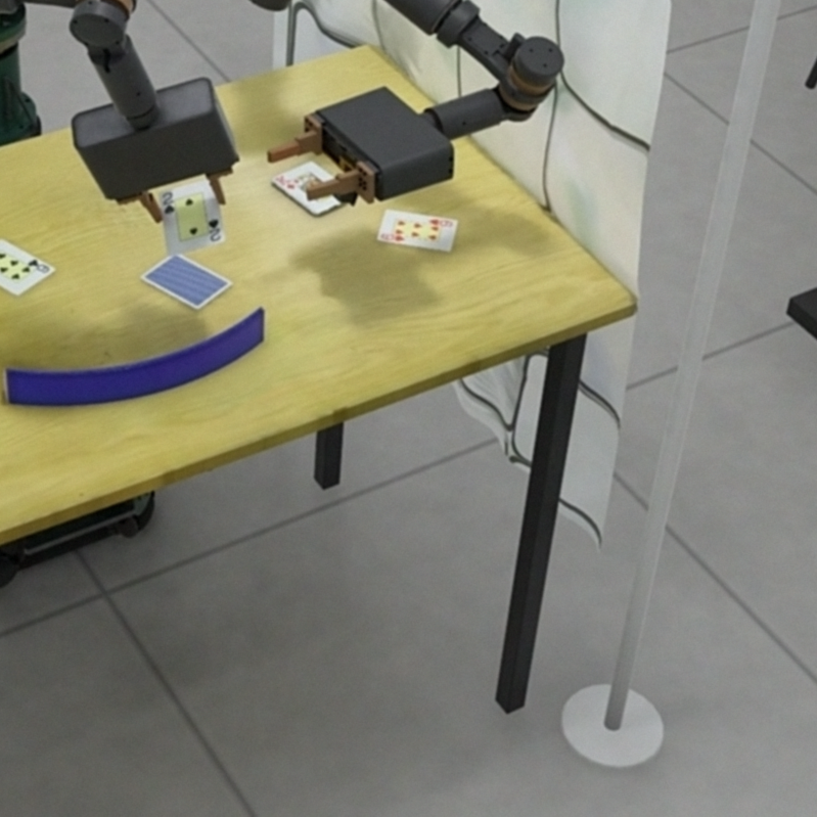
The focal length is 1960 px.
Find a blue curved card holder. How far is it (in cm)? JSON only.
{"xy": [219, 350], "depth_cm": 206.0}
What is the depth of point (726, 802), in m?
2.581
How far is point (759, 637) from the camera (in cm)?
280.7
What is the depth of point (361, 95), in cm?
212.4
